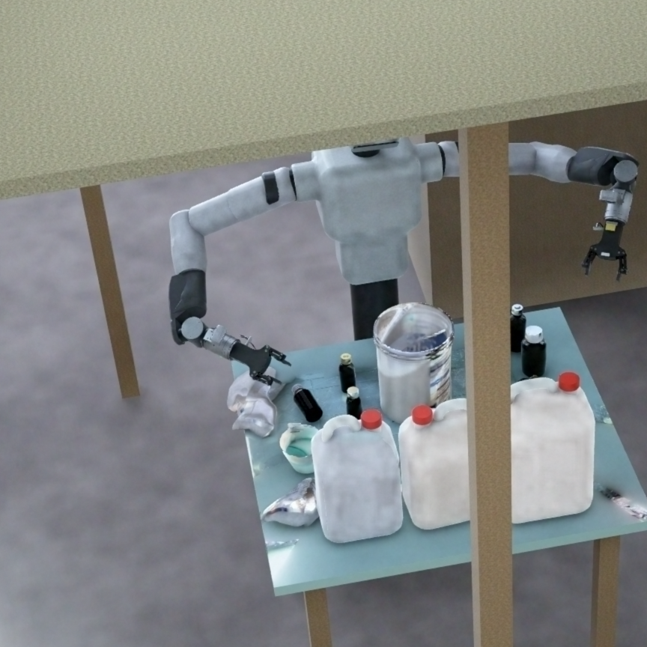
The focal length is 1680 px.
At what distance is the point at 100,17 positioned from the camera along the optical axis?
2.61 metres

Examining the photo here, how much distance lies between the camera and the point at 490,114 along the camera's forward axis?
2.33 meters

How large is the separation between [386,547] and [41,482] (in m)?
1.69

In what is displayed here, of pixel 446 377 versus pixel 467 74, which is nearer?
pixel 467 74

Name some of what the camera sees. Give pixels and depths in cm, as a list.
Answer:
- white cloth [248, 406]: 431.1 cm
- dark glass bottle [306, 399]: 427.5 cm
- crumpled rag [298, 506]: 398.2 cm
- white jerry can [366, 466]: 379.1 cm

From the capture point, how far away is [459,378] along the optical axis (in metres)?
4.37

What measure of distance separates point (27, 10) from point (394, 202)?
1750 millimetres

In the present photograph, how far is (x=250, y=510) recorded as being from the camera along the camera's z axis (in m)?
5.10

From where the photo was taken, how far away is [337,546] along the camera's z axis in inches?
154.89

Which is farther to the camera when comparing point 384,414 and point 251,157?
point 384,414

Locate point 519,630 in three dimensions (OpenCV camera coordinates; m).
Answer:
(0.543, 0.851, 4.649)

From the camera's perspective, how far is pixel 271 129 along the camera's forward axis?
2.32 metres

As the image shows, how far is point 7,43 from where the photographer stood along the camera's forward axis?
2569 millimetres

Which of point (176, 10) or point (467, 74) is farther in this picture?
point (176, 10)

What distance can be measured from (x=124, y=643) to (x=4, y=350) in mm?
1446

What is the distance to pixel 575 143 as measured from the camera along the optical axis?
5.38m

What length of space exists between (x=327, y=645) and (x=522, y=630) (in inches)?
30.64

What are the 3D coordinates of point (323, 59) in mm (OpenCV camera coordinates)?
(-1, -386, 2458)
